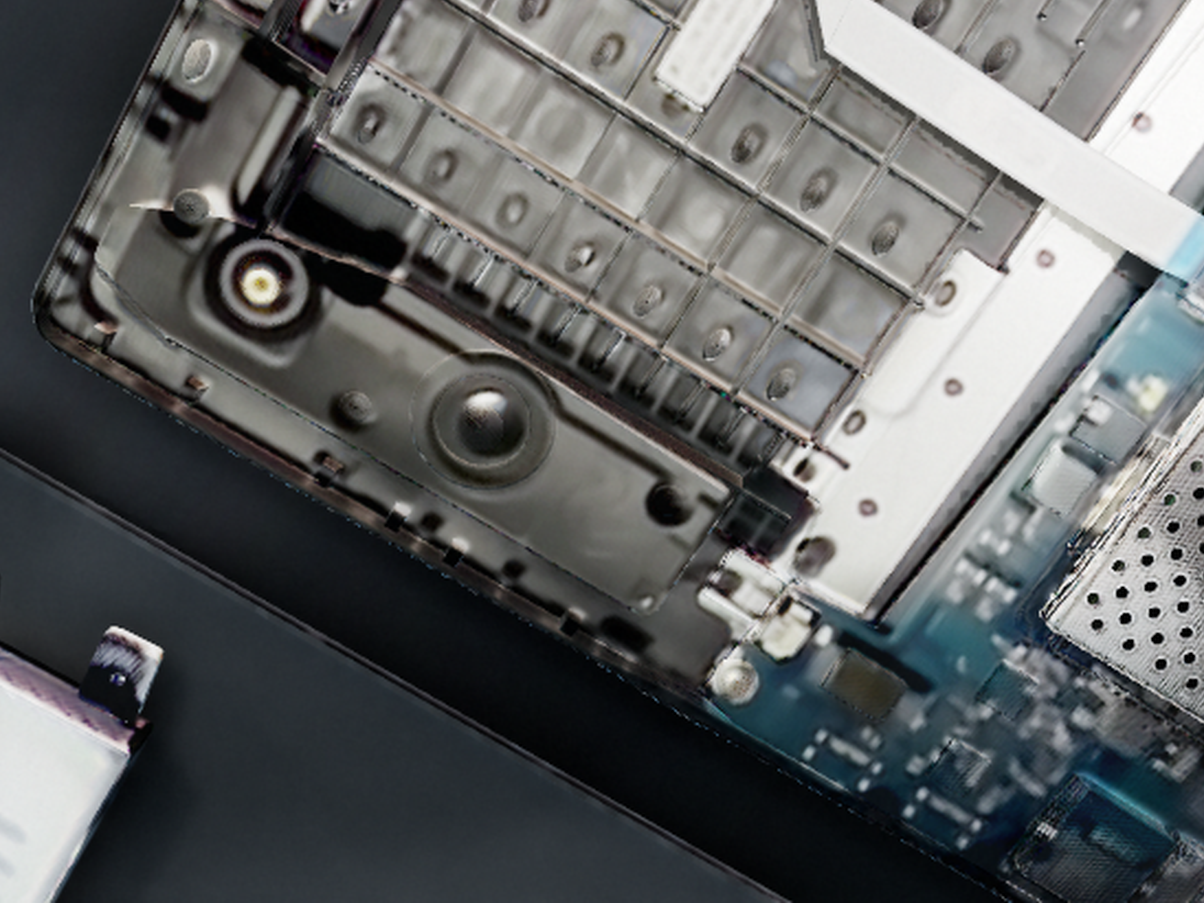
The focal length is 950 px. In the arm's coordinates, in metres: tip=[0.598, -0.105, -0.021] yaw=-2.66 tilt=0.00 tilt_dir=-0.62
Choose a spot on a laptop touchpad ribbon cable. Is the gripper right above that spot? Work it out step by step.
Laptop touchpad ribbon cable: at (1143, 218)
Where the gripper would land: (664, 582)
Offset right in the picture ≈ 0.059 m
Offset up in the picture ≈ 0.048 m
Picture right, in the arm's axes = (cos(yaw), sin(yaw)) = (cos(-2.66), sin(-2.66)) = (-0.886, -0.463)
Picture up, in the arm's axes = (-sin(yaw), cos(yaw)) = (0.463, -0.886)
Move = offset right * picture right + offset up * picture up = 0.059 * (-0.886, -0.463) + 0.048 * (0.463, -0.886) = (-0.030, -0.070) m
Target = tip + move = (0.598, -0.105) + (-0.030, -0.070) = (0.568, -0.175) m
Distance to move = sqrt((-0.030)^2 + (-0.070)^2) = 0.076 m
Lined up (within 0.02 m)? 0.076 >= 0.02, so no
